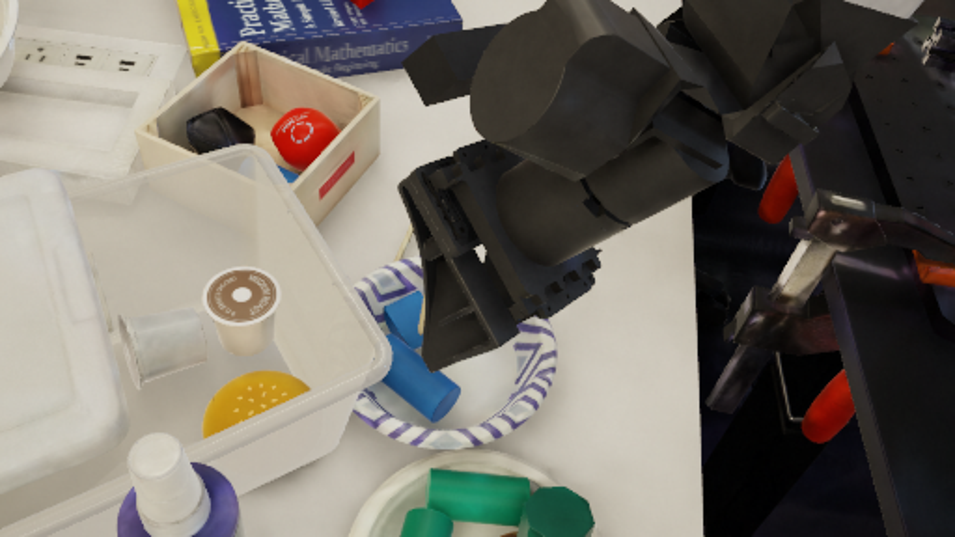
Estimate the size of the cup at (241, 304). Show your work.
Physical size ≈ 6.0 cm
Edges: (241, 267), (241, 356)
Size in pixels = 356 − 267 = 89 px
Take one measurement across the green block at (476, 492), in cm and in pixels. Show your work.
Physical size ≈ 2.9 cm
Edges: (474, 523), (479, 472)
Size in pixels = √((479 − 474)² + (523 − 472)²) = 51 px
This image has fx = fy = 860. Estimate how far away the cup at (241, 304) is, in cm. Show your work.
Depth = focal length × physical size ÷ size in pixels = 860 × 6.0 ÷ 89 = 58.0 cm
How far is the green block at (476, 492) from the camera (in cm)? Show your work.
Depth = focal length × physical size ÷ size in pixels = 860 × 2.9 ÷ 51 = 48.9 cm
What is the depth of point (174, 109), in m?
0.653
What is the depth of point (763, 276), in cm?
169.6
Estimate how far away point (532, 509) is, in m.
0.483
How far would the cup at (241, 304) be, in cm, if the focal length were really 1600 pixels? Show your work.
Depth = focal length × physical size ÷ size in pixels = 1600 × 6.0 ÷ 89 = 107.9 cm
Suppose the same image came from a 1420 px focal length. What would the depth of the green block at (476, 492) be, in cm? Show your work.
Depth = focal length × physical size ÷ size in pixels = 1420 × 2.9 ÷ 51 = 80.7 cm
